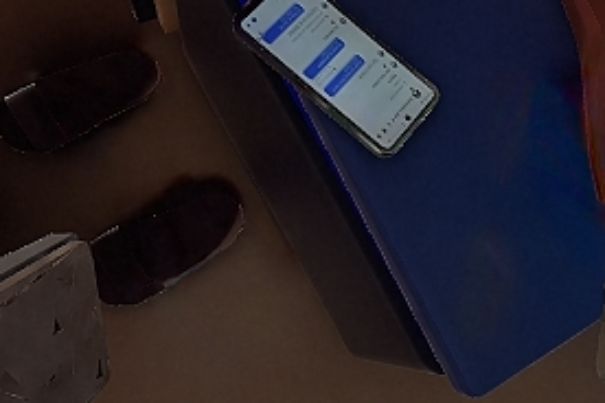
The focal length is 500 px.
[request] How wide is the slipper at pixel (60, 104) where the fingers would close on it?
[reply] 0.099 meters
[request] Sanity check: how long is the slipper at pixel (60, 104) really?
[reply] 0.247 meters
[request] Okay, the slipper at pixel (60, 104) versus the smartphone: which one's closer to the camera?
[reply] the smartphone
